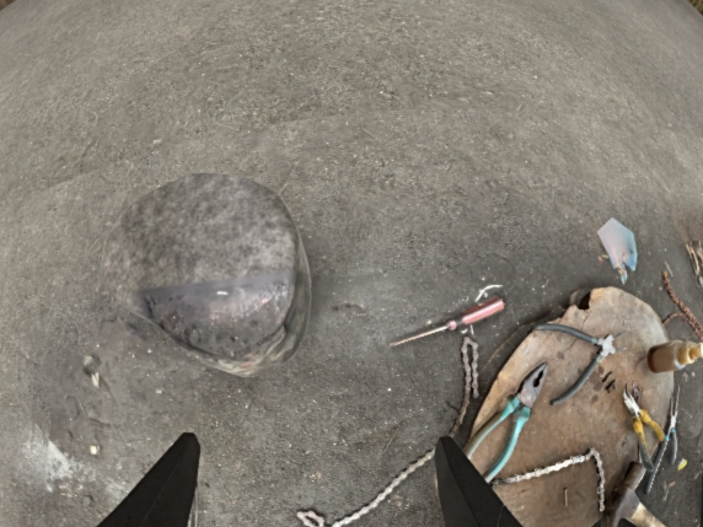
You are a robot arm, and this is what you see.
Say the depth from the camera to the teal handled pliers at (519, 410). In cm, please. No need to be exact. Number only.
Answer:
34
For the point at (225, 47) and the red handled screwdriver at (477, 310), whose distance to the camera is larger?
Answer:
point at (225, 47)
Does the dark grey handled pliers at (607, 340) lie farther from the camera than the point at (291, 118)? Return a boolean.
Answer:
false
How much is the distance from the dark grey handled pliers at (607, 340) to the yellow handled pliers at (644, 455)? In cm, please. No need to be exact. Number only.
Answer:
16
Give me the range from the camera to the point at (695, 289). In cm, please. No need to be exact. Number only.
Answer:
51
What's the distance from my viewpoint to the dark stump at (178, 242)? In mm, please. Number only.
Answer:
329
